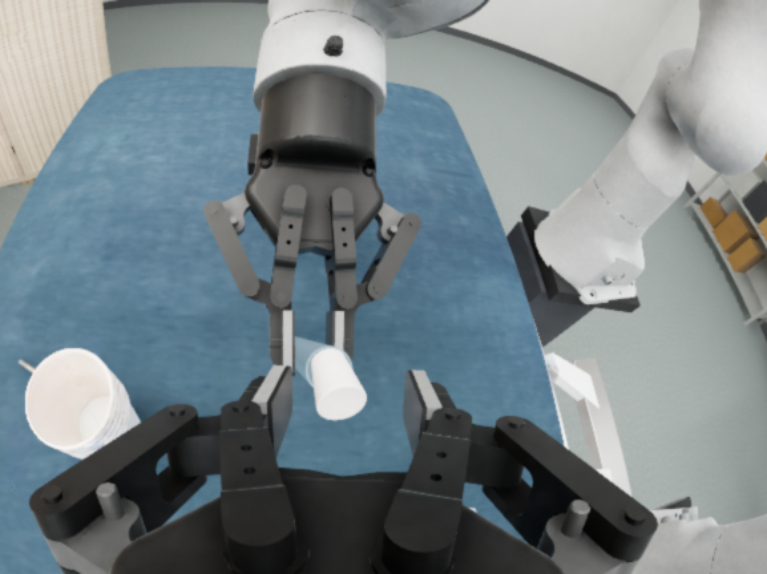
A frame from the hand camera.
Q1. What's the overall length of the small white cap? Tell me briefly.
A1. The longest visible dimension of the small white cap is 3.0 cm.

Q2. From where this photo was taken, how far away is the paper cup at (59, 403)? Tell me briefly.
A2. The camera is separated from the paper cup at (59, 403) by 25.0 cm.

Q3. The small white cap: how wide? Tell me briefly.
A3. The span of the small white cap from edge to edge is 1.8 cm.

